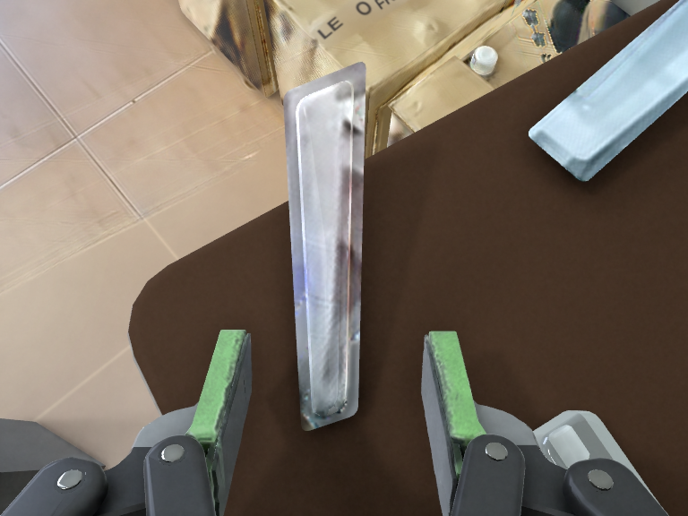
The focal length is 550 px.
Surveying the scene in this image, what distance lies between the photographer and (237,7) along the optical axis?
2.878 ft

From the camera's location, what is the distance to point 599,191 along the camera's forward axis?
202 mm

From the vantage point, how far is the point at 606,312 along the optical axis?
187 mm

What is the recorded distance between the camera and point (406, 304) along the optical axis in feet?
0.615

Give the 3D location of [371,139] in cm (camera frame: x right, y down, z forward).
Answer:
(4.3, -18.6, 85.5)

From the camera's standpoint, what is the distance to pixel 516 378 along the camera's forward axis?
17.9cm

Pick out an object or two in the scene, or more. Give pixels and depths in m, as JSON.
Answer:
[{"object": "blue medical packet", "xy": [614, 92], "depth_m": 0.194}]

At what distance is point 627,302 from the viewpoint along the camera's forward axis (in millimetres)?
188

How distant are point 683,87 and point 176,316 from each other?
0.638ft

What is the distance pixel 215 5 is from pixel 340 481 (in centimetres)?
96.0

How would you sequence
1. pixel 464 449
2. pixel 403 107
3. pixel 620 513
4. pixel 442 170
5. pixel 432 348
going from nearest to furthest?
pixel 620 513 → pixel 464 449 → pixel 432 348 → pixel 442 170 → pixel 403 107

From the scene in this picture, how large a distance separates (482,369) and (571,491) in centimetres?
7.8

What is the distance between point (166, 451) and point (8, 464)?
634 mm

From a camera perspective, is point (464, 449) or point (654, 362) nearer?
point (464, 449)

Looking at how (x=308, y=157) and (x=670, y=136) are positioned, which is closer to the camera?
(x=308, y=157)

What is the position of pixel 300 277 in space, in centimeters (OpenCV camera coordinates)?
(-1.3, 0.6, 16.5)

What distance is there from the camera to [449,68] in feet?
2.449

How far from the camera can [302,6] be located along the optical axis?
0.782m
